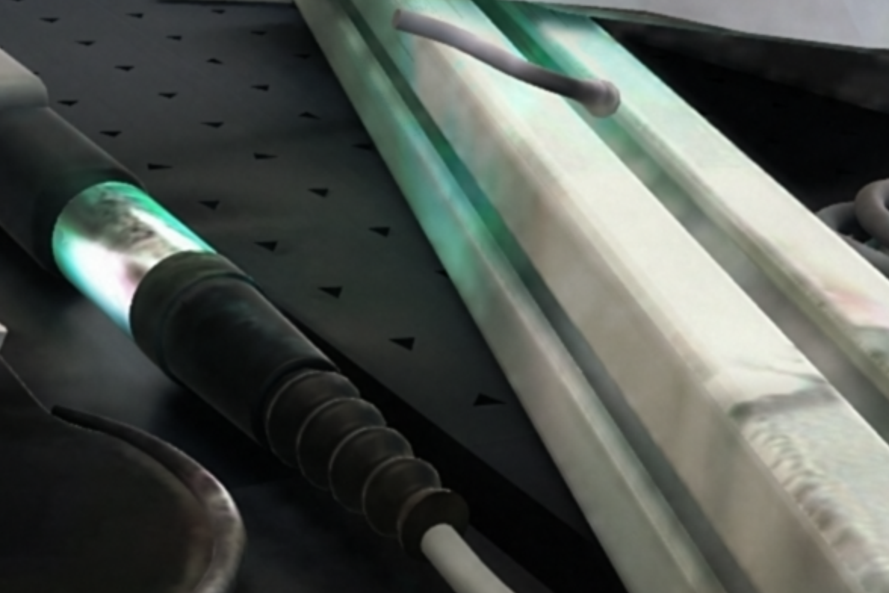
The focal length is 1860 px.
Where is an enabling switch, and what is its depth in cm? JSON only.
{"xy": [30, 153], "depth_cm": 36.5}
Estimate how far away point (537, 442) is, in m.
0.287
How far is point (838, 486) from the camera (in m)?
0.191
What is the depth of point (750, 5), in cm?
35.9
